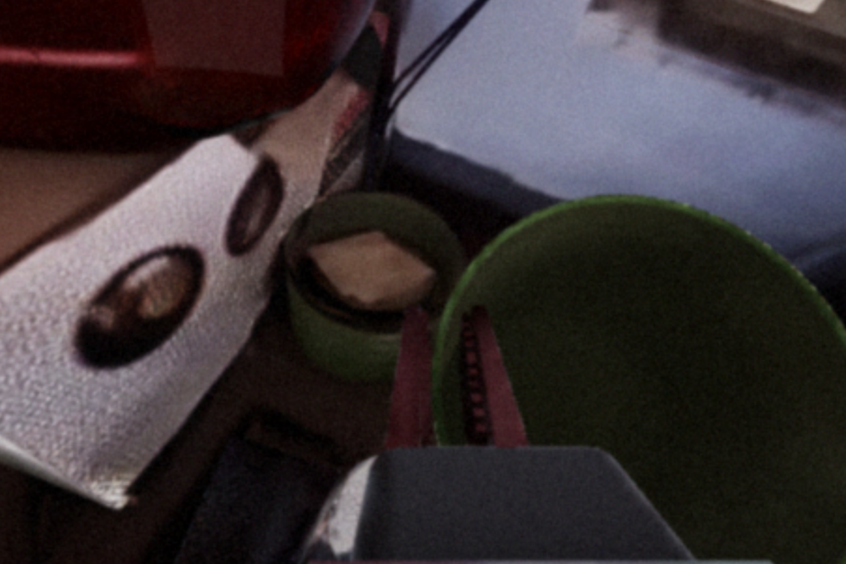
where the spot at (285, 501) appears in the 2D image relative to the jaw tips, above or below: Below
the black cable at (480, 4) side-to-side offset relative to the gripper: Right: 2.6 centimetres
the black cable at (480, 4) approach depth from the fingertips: 19.1 centimetres
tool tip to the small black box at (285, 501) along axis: 1.9 centimetres
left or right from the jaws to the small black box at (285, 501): Left
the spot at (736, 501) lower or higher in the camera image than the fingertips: Lower
